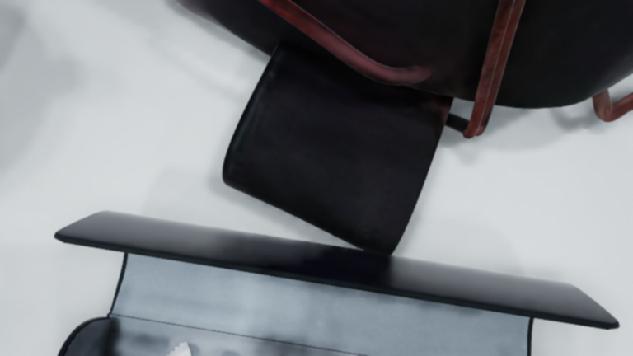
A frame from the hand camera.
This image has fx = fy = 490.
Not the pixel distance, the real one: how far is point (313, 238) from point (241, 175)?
0.047 meters

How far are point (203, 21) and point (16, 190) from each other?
0.107 meters

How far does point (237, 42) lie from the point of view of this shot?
0.216 meters

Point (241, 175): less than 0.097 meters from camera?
Nope

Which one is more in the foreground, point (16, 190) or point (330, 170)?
Point (330, 170)

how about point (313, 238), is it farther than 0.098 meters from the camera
Yep

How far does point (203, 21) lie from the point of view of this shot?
0.218 meters

